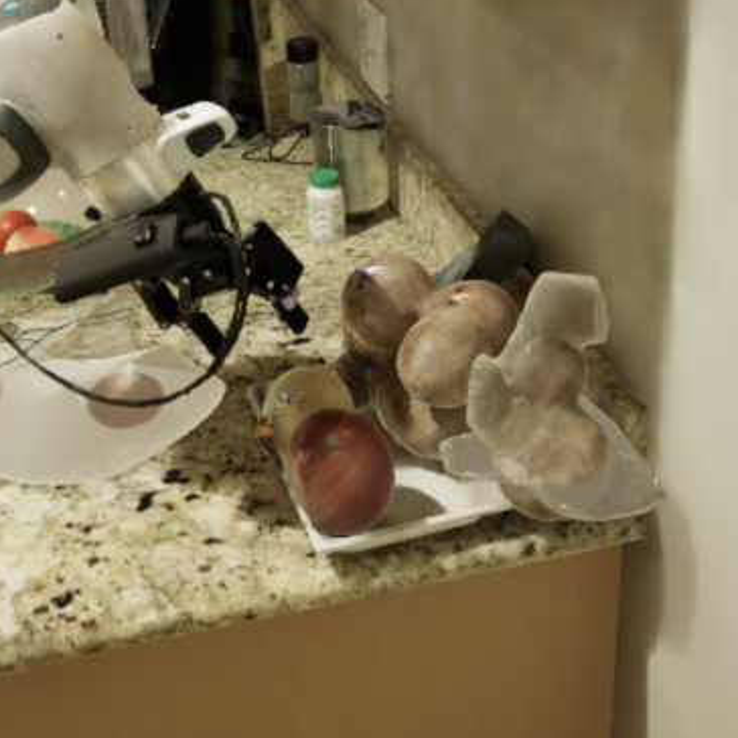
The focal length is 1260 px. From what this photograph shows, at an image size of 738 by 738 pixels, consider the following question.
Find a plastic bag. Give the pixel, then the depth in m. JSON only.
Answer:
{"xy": [507, 392], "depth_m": 0.991}

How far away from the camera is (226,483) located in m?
1.166

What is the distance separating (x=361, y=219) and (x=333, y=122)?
0.135m

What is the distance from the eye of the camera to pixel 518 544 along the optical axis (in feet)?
3.542

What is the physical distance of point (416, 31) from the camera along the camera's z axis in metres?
1.507

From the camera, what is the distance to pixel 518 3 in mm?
1170

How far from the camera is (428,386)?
1051 millimetres

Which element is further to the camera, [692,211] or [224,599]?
[224,599]

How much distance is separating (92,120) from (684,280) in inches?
18.13

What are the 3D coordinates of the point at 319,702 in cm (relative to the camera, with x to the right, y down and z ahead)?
(-4.5, 30.1, 116.0)

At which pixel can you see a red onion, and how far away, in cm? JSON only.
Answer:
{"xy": [329, 443], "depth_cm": 101.9}

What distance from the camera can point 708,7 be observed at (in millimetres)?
836

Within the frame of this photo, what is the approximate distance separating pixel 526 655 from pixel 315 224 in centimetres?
63.2

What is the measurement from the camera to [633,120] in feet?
3.211

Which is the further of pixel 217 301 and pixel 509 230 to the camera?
pixel 217 301

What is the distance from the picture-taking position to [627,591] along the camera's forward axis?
46.20 inches

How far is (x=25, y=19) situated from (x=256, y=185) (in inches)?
34.09

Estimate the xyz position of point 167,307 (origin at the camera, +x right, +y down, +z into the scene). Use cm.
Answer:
(-17.9, -5.5, 112.1)

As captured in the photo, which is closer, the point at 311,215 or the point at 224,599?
the point at 224,599
